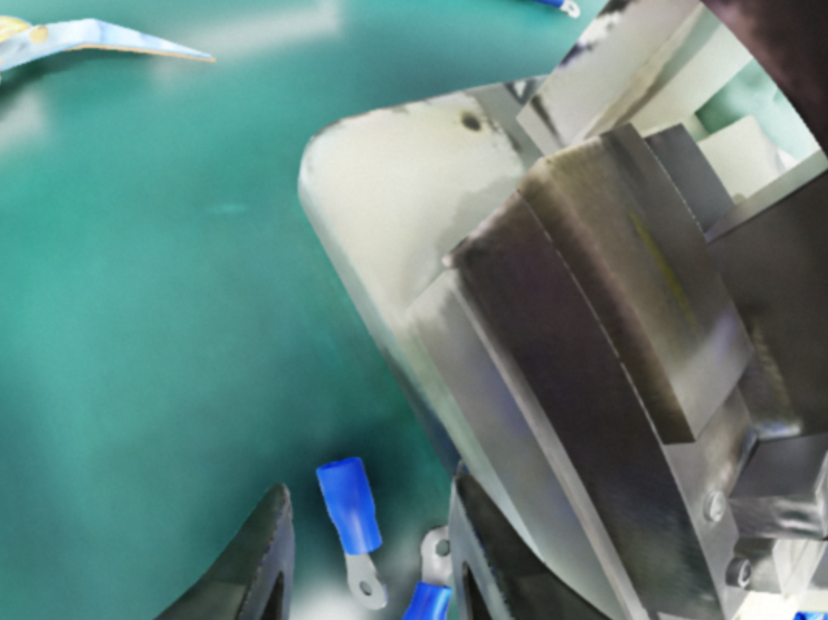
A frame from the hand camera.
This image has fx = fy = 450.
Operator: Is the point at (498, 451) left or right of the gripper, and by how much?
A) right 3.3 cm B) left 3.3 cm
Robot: A) right 3.3 cm
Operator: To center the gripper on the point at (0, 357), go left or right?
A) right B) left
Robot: B) left
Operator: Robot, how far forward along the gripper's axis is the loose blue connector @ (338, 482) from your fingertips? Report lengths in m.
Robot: 0.010 m
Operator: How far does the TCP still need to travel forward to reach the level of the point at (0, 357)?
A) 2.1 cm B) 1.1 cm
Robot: A) 2.1 cm
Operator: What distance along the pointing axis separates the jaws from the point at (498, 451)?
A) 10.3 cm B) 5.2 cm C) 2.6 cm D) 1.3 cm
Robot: D) 1.3 cm
